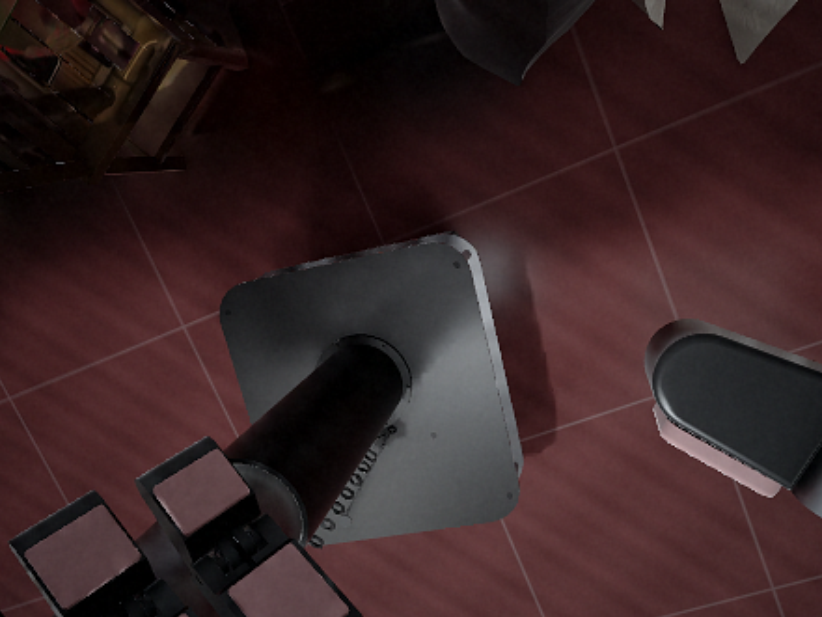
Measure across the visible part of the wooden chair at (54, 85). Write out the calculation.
Real span ≈ 33.8 cm
Opposite edges: (44, 6), (66, 180)
Apparent span = sqrt((66 - 44)^2 + (180 - 6)^2) = 175 px
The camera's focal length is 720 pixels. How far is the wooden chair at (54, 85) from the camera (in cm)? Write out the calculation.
Depth = focal length * real span / apparent span = 720 * 33.8 / 175 = 139.1 cm
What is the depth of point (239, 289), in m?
1.45
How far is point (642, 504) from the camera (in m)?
1.86
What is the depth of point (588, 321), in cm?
175.9
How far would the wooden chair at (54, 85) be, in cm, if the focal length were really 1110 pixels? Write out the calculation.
Depth = focal length * real span / apparent span = 1110 * 33.8 / 175 = 214.4 cm
